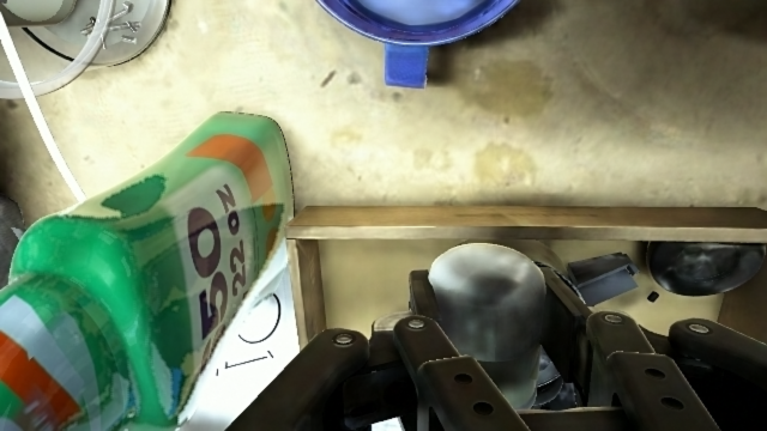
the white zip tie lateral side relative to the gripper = Left.
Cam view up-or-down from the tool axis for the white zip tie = Up.
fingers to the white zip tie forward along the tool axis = 54 mm.
